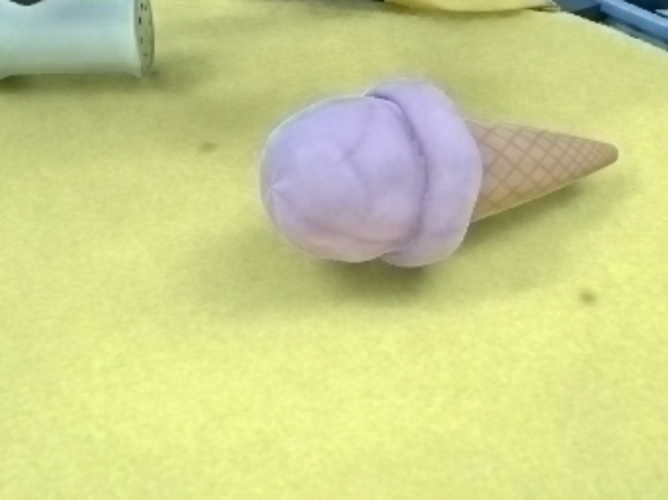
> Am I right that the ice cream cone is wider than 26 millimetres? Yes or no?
yes
